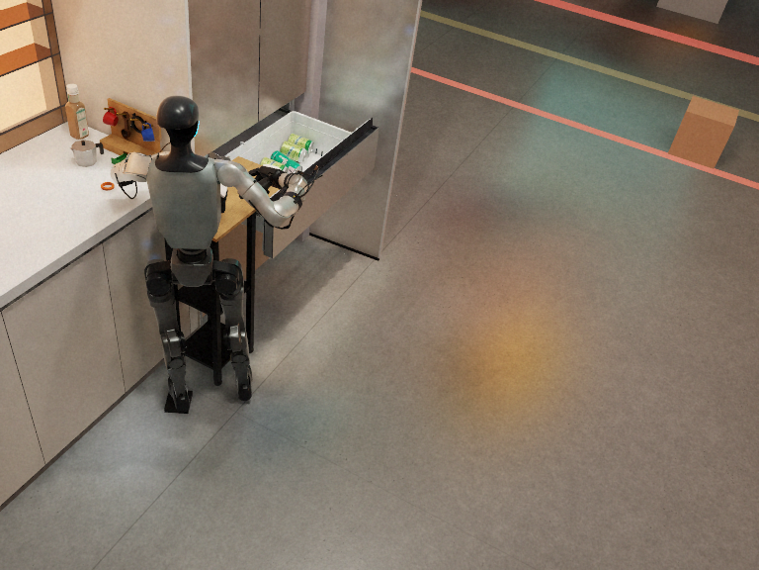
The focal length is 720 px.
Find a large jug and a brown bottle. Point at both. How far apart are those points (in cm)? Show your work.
Large jug: at (89, 152), depth ≈ 254.0 cm
Brown bottle: at (75, 132), depth ≈ 268.0 cm
Difference in the image plane ≈ 14.9 cm
Depth difference = 268.0 - 254.0 = 14.0 cm
Total distance = √(difference in the image plane² + depth difference²) = √(14.9² + 14.0²) = 20.4 cm
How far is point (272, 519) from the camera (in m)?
2.557
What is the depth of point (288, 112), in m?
3.274
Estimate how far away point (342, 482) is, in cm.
270.8
